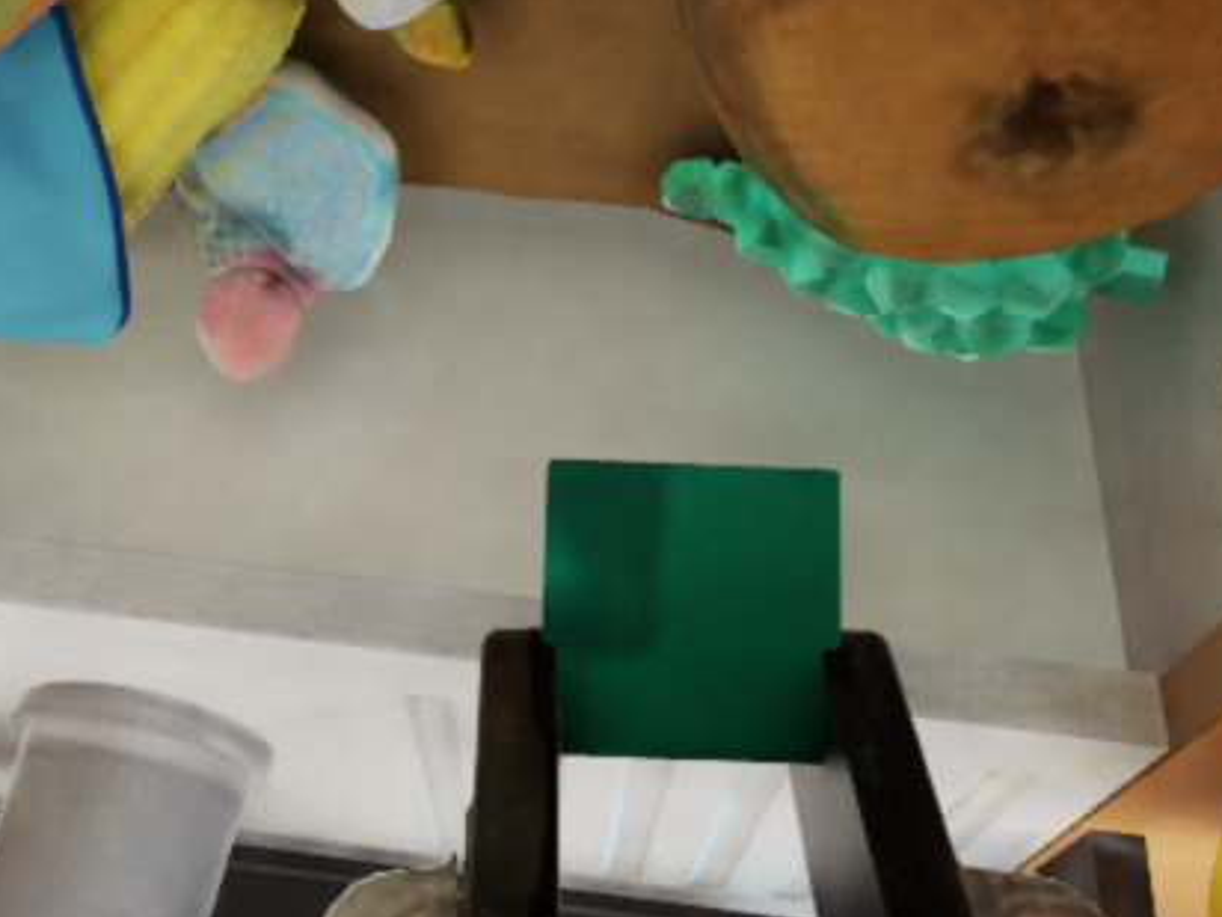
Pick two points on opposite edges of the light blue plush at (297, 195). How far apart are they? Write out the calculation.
True size ≈ 4.1 cm
Endpoints: (199, 297), (373, 117)
Size in pixels = √((373 − 199)² + (297 − 117)²) = 250 px
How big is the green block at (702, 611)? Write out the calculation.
True size ≈ 2.9 cm
Endpoints: (543, 606), (841, 617)
Size in pixels = √((841 − 543)² + (617 − 606)²) = 298 px
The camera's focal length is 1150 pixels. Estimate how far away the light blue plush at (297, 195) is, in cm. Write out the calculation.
Distance from the camera = focal length × true size / size in pixels = 1150 × 4.1 / 250 = 18.9 cm
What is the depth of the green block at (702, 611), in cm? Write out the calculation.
Distance from the camera = focal length × true size / size in pixels = 1150 × 2.9 / 298 = 11.2 cm
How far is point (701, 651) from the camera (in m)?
0.111
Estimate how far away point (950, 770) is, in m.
0.179
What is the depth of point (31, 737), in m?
0.196
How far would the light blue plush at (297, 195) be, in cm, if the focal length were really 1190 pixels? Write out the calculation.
Distance from the camera = focal length × true size / size in pixels = 1190 × 4.1 / 250 = 19.5 cm
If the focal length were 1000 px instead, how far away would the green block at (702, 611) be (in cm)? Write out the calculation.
Distance from the camera = focal length × true size / size in pixels = 1000 × 2.9 / 298 = 9.7 cm
